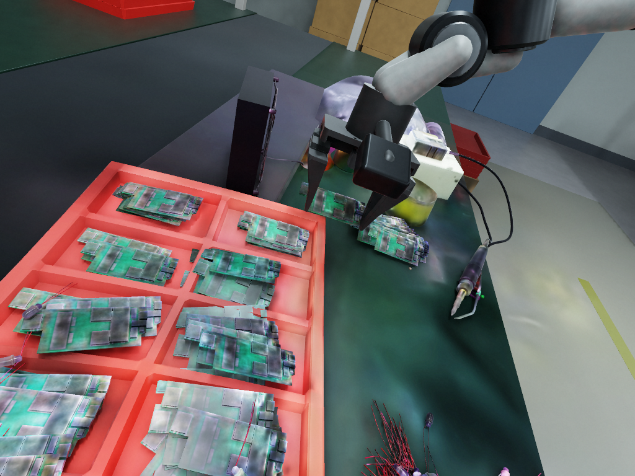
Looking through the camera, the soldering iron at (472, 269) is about 49 centimeters away.
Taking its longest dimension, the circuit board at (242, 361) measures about 7 centimeters.
